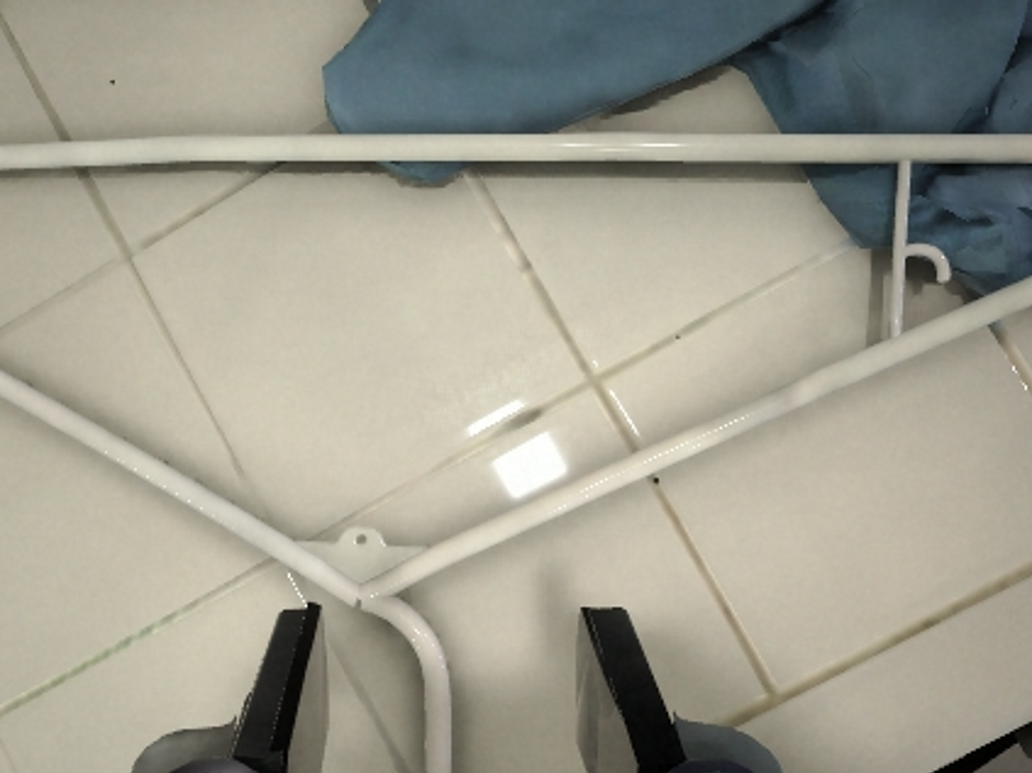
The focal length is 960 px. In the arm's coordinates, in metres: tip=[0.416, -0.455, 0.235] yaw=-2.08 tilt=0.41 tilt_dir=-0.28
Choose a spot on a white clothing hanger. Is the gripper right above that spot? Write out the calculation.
White clothing hanger: pixel (342, 574)
Spot straight below the gripper: (482, 567)
Error right in the picture ≈ -0.042 m
Error up in the picture ≈ -0.002 m
Picture right, in the arm's axes = (cos(yaw), sin(yaw)) = (cos(-2.08), sin(-2.08)) = (-0.487, -0.873)
Picture up, in the arm's axes = (-sin(yaw), cos(yaw)) = (0.873, -0.487)
Move = error right * picture right + error up * picture up = -0.042 * (-0.487, -0.873) + (-0.002) * (0.873, -0.487) = (0.019, 0.038) m
New position = tip + move = (0.416, -0.455) + (0.019, 0.038) = (0.435, -0.417) m
Distance to move = sqrt(0.019^2 + 0.038^2) = 0.042 m
Lined up (within 0.02 m)? 0.042 >= 0.02, so no
